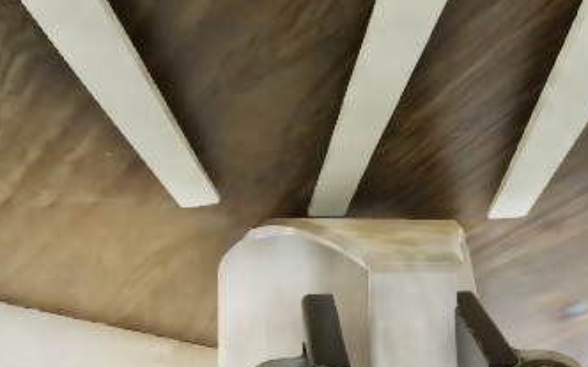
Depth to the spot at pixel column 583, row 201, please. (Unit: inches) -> 8.2
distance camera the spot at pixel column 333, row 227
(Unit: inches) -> 7.1
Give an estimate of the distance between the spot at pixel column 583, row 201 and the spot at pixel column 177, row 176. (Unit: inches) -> 4.4
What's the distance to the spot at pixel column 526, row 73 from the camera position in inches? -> 6.3
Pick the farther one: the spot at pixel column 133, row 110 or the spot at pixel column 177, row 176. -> spot at pixel column 177, row 176
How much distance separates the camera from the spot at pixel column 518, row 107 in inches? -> 6.7
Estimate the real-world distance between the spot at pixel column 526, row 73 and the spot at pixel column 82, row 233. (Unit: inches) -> 4.8
